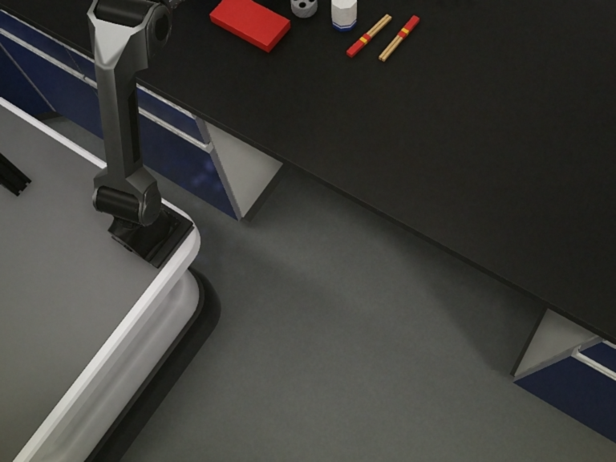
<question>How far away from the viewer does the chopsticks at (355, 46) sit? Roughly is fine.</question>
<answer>Its depth is about 1.16 m.</answer>
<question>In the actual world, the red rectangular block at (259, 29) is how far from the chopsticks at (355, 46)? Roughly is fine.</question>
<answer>Somewhere around 0.20 m.</answer>
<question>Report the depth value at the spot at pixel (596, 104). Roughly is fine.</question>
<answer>That's 1.09 m.</answer>
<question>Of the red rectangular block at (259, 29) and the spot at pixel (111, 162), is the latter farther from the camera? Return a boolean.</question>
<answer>False</answer>
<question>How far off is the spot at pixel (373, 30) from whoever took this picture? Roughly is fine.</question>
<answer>Roughly 1.18 m from the viewpoint.</answer>
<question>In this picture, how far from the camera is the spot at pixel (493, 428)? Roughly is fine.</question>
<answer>I'd estimate 1.61 m.</answer>
